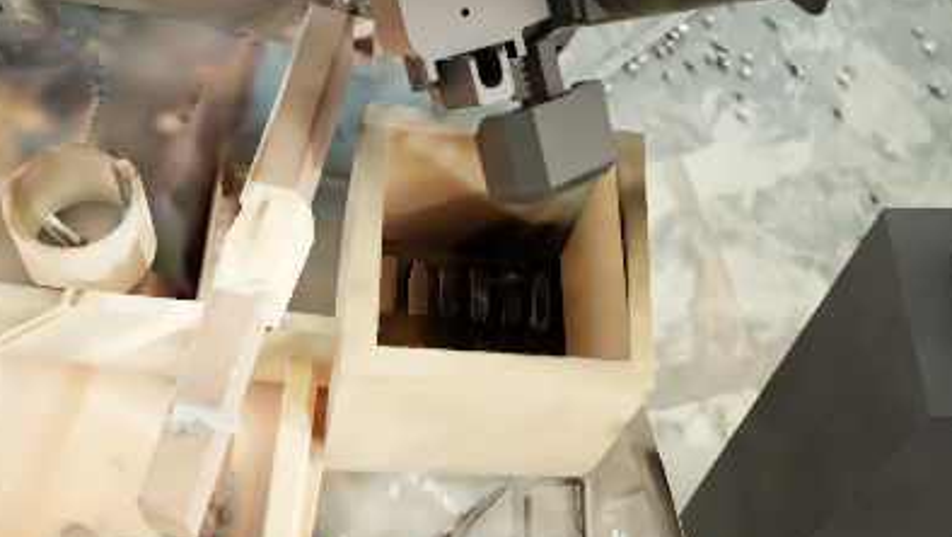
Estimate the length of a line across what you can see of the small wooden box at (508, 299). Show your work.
Physical size ≈ 14.7 cm
Edges: (338, 284), (652, 312)
Size in pixels = √((652 - 338)² + (312 - 284)²) = 315 px
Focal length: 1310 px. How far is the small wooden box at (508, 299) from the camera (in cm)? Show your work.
Depth = focal length · physical size / size in pixels = 1310 · 14.7 / 315 = 61.1 cm
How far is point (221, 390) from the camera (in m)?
0.522
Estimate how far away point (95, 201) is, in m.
0.750
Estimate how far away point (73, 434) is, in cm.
67.4
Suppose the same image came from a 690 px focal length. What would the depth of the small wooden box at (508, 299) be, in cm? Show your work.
Depth = focal length · physical size / size in pixels = 690 · 14.7 / 315 = 32.2 cm
